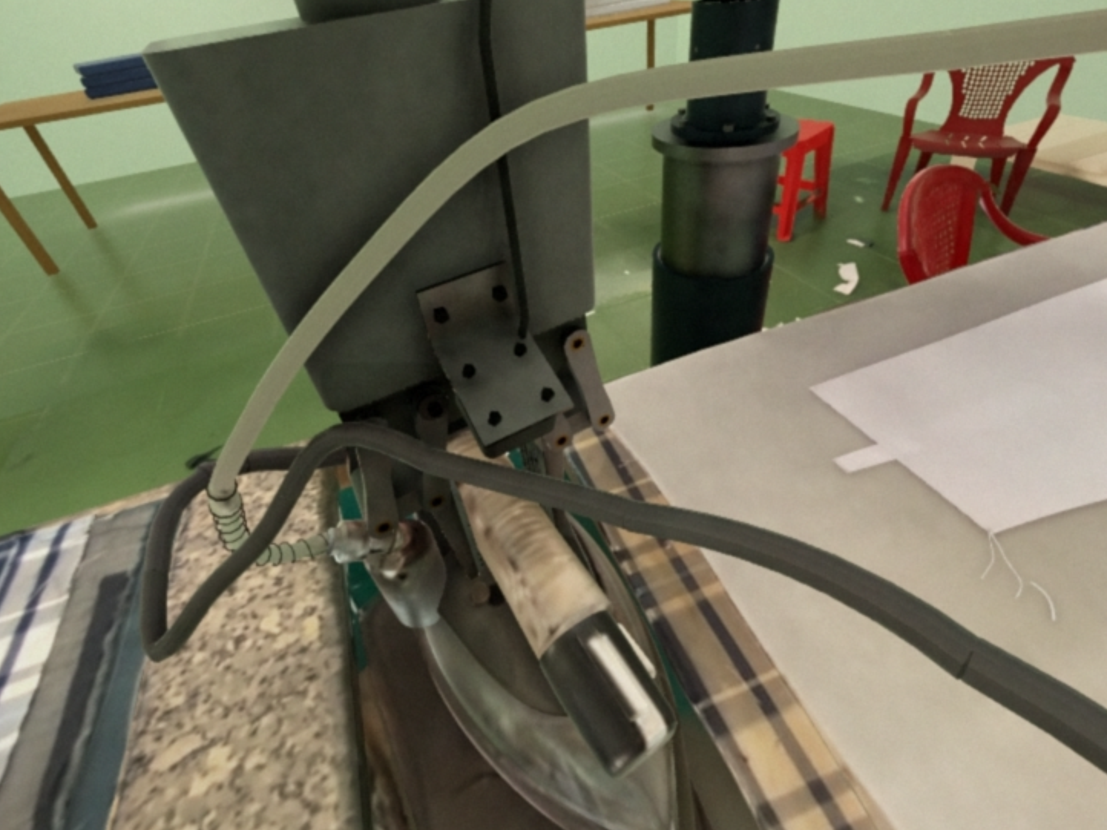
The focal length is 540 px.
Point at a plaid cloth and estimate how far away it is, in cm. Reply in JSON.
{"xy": [804, 775], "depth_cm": 24.5}
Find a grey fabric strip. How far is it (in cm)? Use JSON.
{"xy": [51, 714], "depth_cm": 30.3}
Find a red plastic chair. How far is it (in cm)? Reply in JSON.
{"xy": [914, 269], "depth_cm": 109.9}
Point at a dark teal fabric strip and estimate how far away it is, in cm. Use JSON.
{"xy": [94, 803], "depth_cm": 26.8}
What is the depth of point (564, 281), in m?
0.170
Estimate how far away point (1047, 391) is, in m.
0.410
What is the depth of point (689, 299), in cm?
68.3
